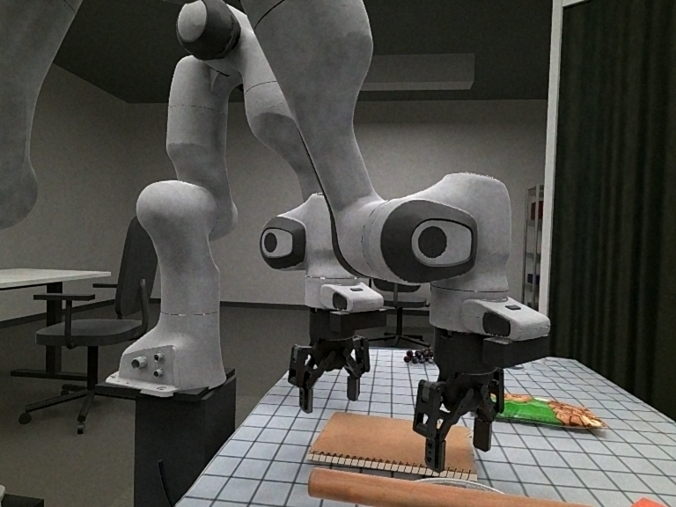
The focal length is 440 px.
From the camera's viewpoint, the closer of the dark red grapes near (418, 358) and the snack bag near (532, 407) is the snack bag.
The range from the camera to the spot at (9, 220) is 46 centimetres.
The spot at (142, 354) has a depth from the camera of 84 centimetres.
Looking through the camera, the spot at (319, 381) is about 92 centimetres away.
